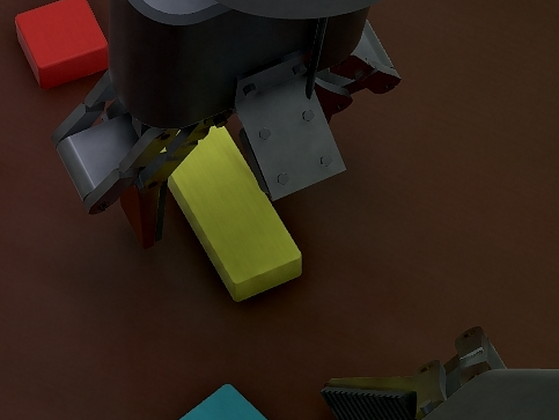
How much distance lies between the point at 529,79 and the red block seen at 59,58, point to point (millimetres)? Number only. -> 187
Tell me if the point at 272,71 is farther away than the red block seen at 59,58. (Y/N) -> N
Can you tell me which is farther away, the point at 322,185 or the point at 220,117? -> point at 322,185
How far does the point at 39,267 lie from the point of view of this shot (millimetres)? Number only. -> 988
Is the point at 529,79 more distant from the camera than 600mm? (Y/N) -> Y
